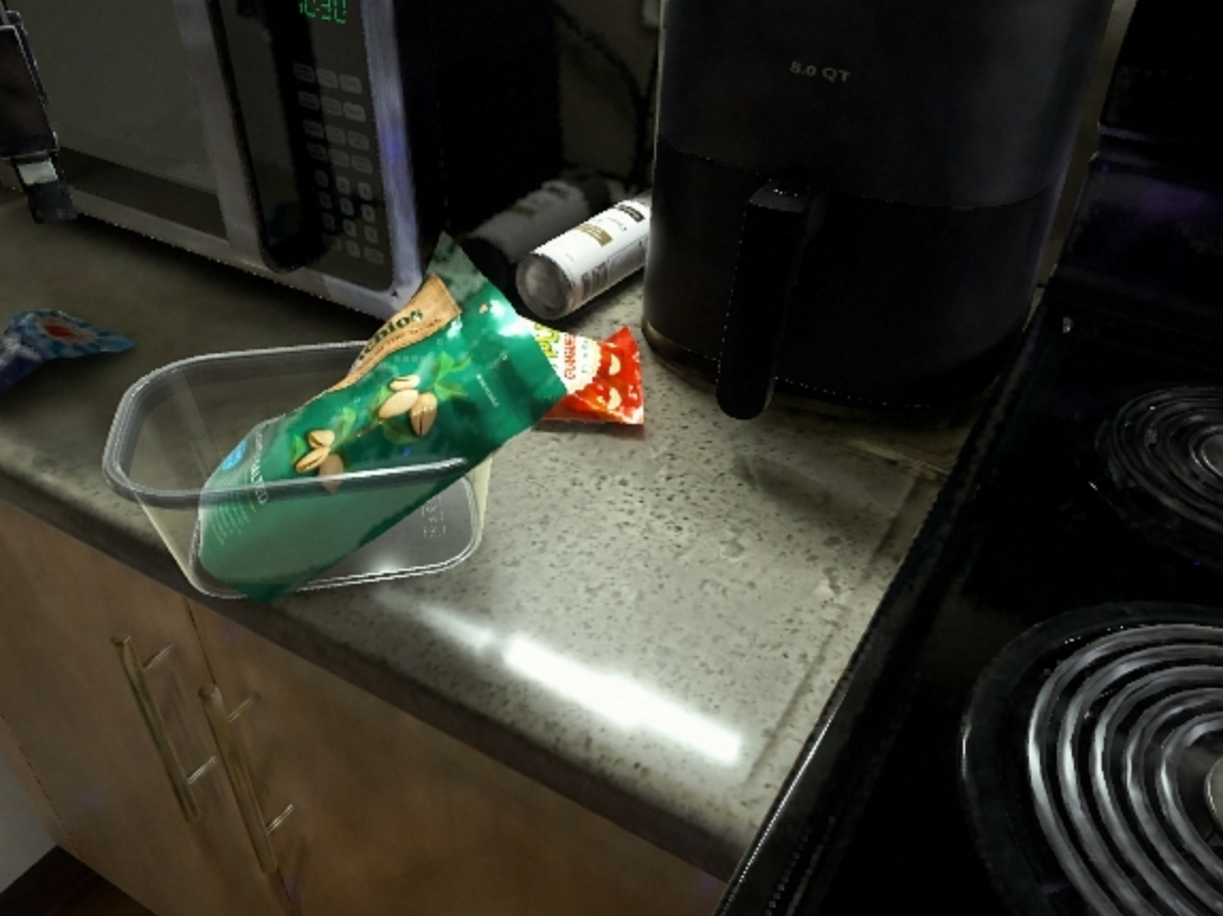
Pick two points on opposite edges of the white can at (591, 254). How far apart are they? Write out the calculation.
Real span ≈ 5.2 cm
Edge pixels: (577, 227), (610, 287)
Apparent span = √((610 − 577)² + (287 − 227)²) = 68 px
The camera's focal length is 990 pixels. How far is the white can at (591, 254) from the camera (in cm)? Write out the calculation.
Distance from the camera = focal length × real span ÷ apparent span = 990 × 5.2 ÷ 68 = 75.7 cm
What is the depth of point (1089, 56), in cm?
56.2
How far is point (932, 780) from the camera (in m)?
0.379
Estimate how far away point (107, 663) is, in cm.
77.6
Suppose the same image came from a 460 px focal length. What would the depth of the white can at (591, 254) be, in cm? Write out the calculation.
Distance from the camera = focal length × real span ÷ apparent span = 460 × 5.2 ÷ 68 = 35.2 cm
